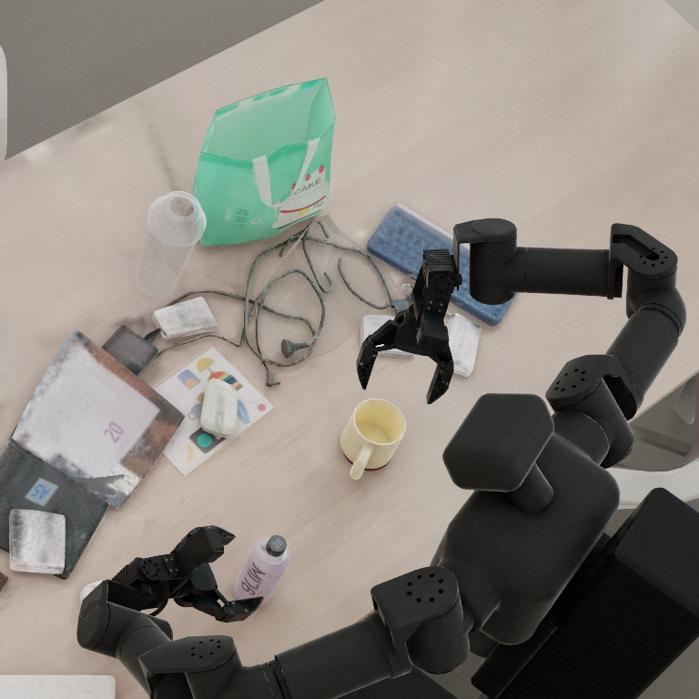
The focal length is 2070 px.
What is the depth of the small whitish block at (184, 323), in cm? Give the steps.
Real size ≈ 6.0 cm
Edges: (179, 303), (188, 335)
Size in the image = √((188 - 179)² + (335 - 303)²) = 33 px
Distance from the camera = focal length · real size / size in the image = 2070 · 6.0 / 33 = 376.4 cm
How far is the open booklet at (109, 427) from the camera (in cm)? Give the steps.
Real size ≈ 23.1 cm
Edges: (40, 381), (157, 459)
Size in the image = √((157 - 40)² + (459 - 381)²) = 141 px
Distance from the camera = focal length · real size / size in the image = 2070 · 23.1 / 141 = 339.1 cm
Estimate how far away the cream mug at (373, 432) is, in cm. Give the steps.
Real size ≈ 14.7 cm
Edges: (350, 476), (389, 402)
Size in the image = √((389 - 350)² + (476 - 402)²) = 84 px
Distance from the camera = focal length · real size / size in the image = 2070 · 14.7 / 84 = 362.2 cm
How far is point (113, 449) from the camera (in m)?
3.388
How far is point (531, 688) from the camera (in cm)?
308.2
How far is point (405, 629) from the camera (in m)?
2.746
